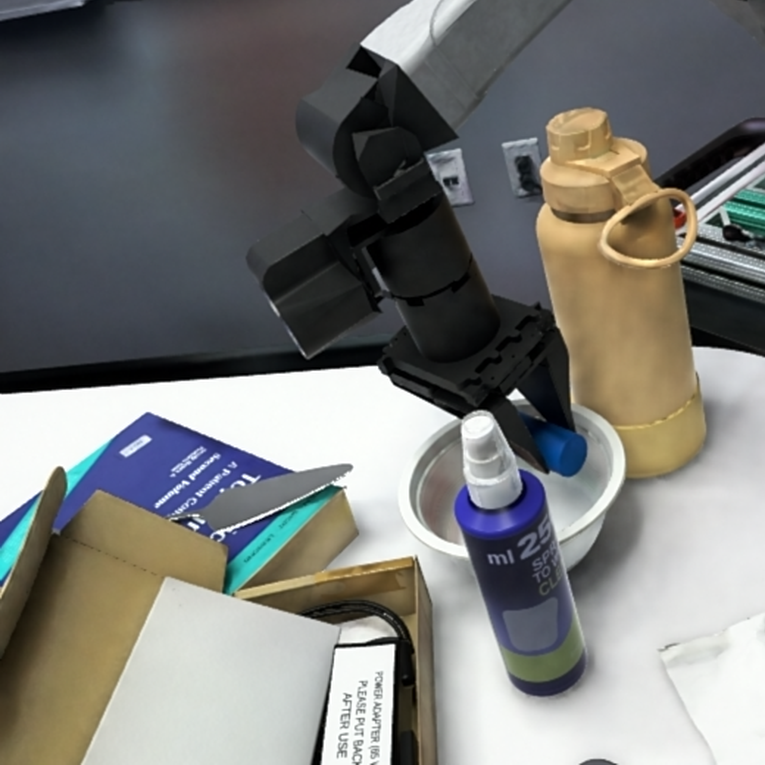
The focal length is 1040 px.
[request] Jaw opening for the purple spray bottle @ (x=540, y=627), in millimeters?
[reply] 49 mm
[request] how far is the silver cake server @ (x=267, y=497) from the purple spray bottle @ (x=540, y=627) in real life
Report lengths in millimeters.
[reply] 253 mm
[request] whats closer to the camera the purple spray bottle @ (x=540, y=627) or the silver cake server @ (x=267, y=497)
[reply] The purple spray bottle
